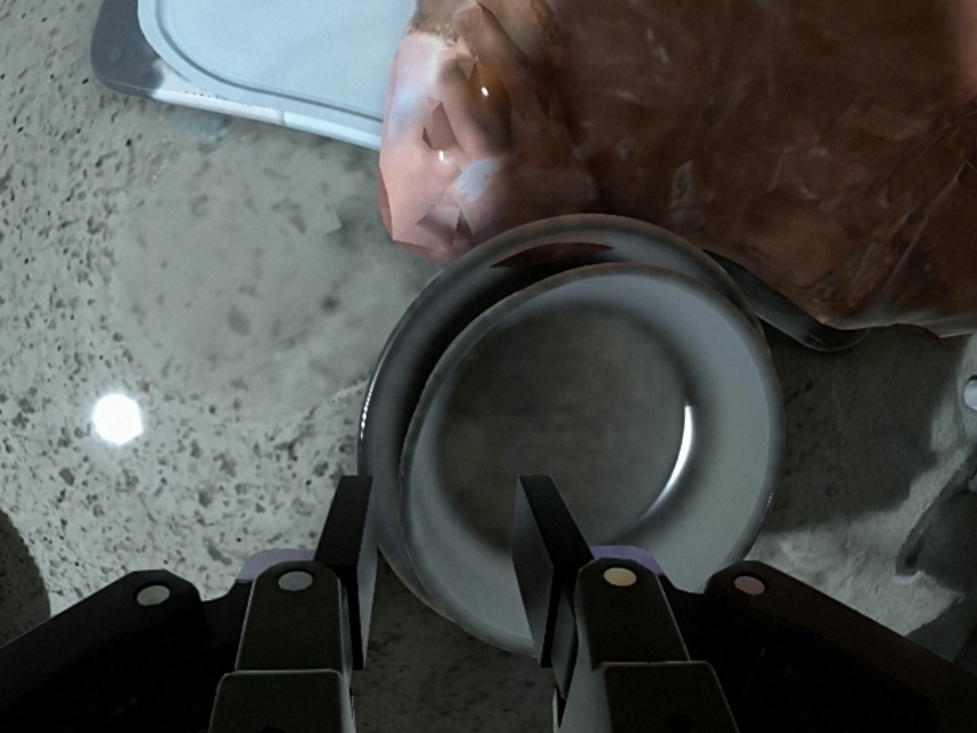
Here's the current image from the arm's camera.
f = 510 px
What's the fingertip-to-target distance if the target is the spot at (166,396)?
102 mm

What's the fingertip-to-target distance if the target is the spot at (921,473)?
279 mm

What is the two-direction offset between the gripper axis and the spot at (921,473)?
right 269 mm, down 28 mm

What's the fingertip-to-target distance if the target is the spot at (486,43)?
113 mm

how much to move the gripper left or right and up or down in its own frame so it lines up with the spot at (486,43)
right 10 mm, up 111 mm

